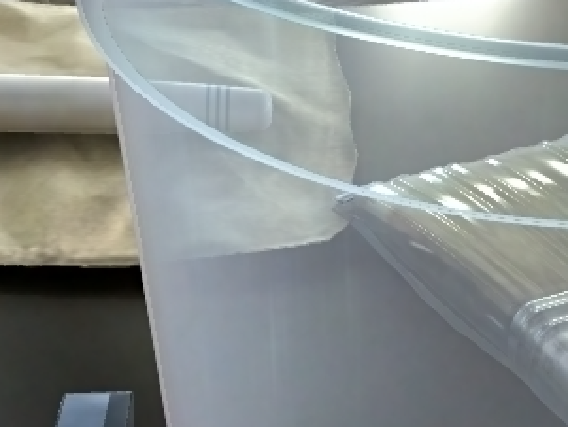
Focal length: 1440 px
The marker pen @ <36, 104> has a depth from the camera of 289mm.
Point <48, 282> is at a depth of 261mm.
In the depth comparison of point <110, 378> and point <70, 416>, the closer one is point <70, 416>.
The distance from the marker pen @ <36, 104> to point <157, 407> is 81mm.
